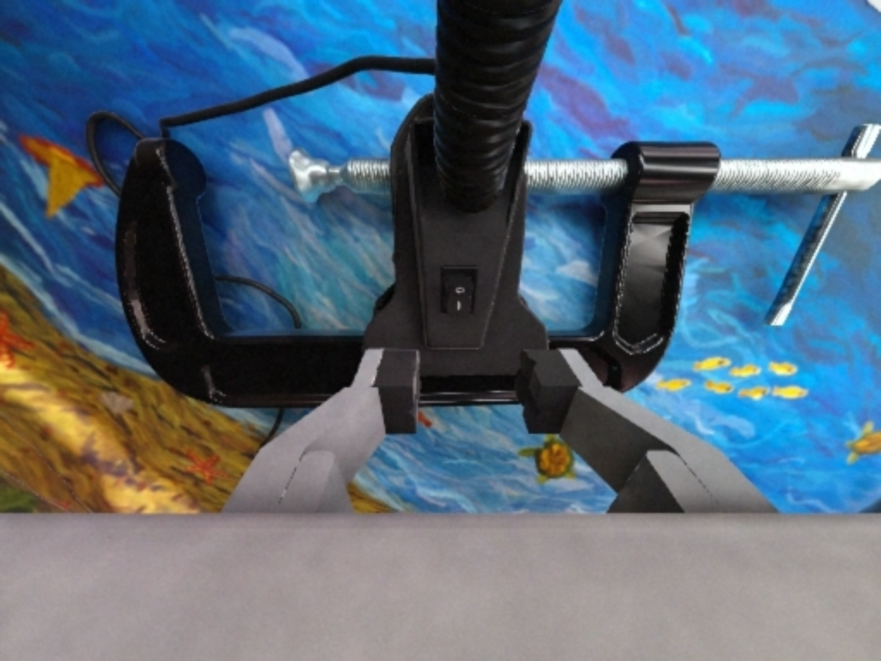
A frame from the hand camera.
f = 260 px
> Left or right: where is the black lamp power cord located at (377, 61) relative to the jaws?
left
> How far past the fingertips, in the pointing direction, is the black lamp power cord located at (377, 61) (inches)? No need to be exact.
around 2 inches
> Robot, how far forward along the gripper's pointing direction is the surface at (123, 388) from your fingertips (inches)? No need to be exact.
around 3 inches
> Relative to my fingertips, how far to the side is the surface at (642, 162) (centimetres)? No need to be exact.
8 centimetres to the right
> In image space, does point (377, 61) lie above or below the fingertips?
above
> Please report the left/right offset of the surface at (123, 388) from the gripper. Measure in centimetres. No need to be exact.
23 centimetres to the left
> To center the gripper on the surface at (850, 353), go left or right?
right
